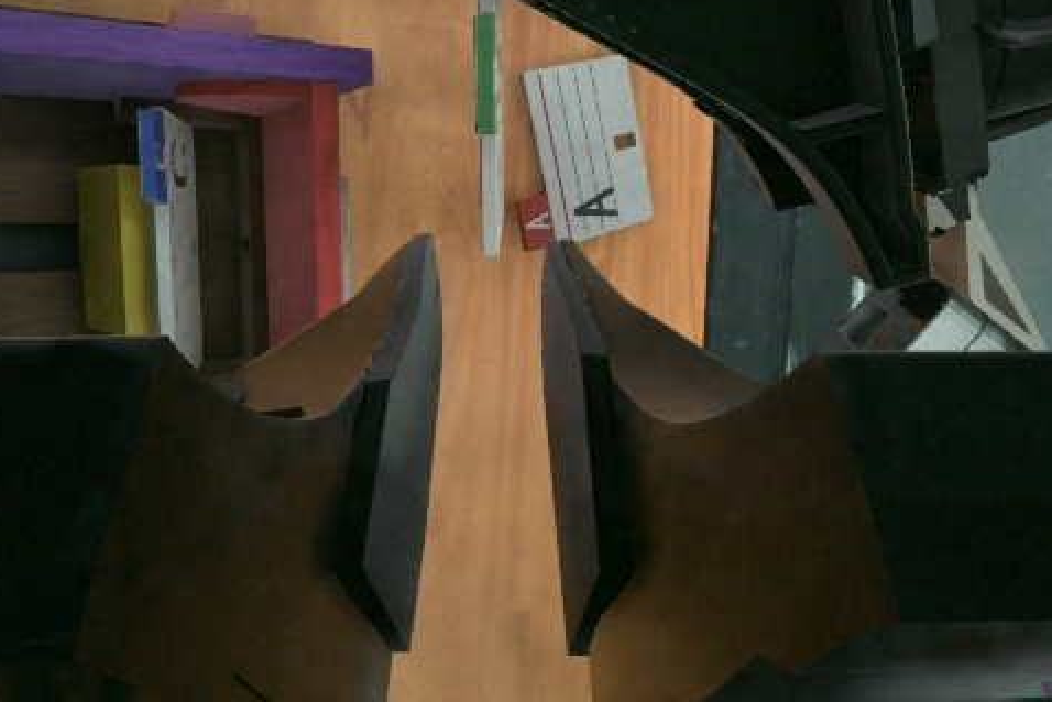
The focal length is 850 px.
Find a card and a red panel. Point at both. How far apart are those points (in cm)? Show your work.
Card: pixel (571, 146), depth ≈ 41.6 cm
Red panel: pixel (315, 181), depth ≈ 25.0 cm
Difference across the image ≈ 8.9 cm
Depth difference = 41.6 - 25.0 = 16.6 cm
Straight-line distance = sqrt(difference across the image^2 + depth difference^2) = sqrt(8.9^2 + 16.6^2) = 18.8 cm
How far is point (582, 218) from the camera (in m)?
0.424
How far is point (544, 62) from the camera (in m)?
0.410
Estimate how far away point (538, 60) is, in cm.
40.8
